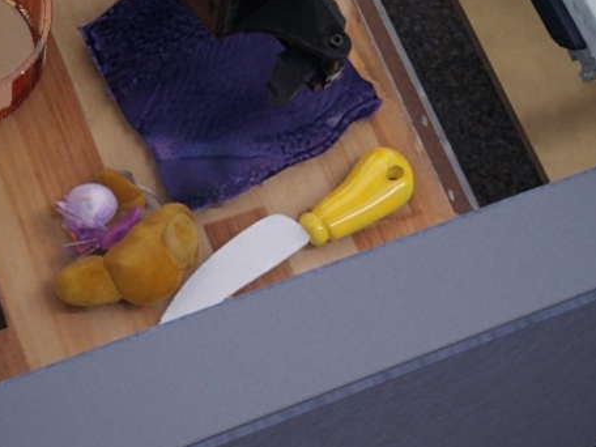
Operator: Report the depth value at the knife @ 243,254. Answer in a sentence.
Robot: Relative to the camera, the knife @ 243,254 sits at a depth of 27.2 inches.
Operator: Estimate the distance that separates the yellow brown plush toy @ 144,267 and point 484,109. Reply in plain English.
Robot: Straight-line distance, the yellow brown plush toy @ 144,267 to point 484,109: 29.0 inches.
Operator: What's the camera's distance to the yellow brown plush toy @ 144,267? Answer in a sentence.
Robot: Judging by eye, the yellow brown plush toy @ 144,267 is 25.9 inches from the camera.
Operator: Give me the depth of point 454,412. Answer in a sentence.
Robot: Point 454,412 appears at a camera distance of 21.1 inches.
